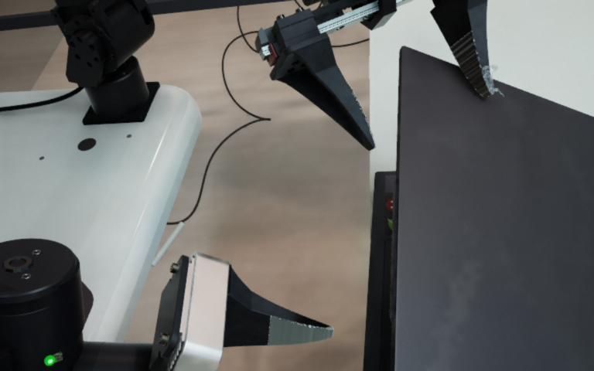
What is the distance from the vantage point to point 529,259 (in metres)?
0.355

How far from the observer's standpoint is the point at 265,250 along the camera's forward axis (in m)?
1.520

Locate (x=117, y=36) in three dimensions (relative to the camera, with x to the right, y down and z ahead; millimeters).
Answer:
(-165, -137, 606)

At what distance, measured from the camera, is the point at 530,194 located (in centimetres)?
39.3

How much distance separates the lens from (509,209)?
37.7cm

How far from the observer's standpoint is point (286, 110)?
74.31 inches

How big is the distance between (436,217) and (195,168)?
1.456 meters

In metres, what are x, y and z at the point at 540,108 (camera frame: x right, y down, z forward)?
(0.171, -0.054, 0.462)

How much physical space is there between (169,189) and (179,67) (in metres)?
1.583

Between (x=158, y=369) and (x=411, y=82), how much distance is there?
0.776 ft

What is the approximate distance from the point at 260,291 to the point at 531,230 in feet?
3.631

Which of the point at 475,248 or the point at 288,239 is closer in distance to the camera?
the point at 475,248

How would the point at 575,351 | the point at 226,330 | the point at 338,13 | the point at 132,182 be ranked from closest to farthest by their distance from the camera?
the point at 575,351
the point at 338,13
the point at 226,330
the point at 132,182

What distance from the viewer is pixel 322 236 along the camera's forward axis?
60.01 inches

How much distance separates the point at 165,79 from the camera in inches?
82.66

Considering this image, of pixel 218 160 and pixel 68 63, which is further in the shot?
pixel 218 160

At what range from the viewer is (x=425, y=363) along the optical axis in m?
0.288

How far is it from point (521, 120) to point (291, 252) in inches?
42.92

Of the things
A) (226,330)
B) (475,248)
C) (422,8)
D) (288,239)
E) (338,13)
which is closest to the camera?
(475,248)

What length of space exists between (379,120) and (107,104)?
10.84 inches

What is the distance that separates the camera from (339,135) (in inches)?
69.80

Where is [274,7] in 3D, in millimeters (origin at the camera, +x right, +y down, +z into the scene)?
(-81, -634, 2331)
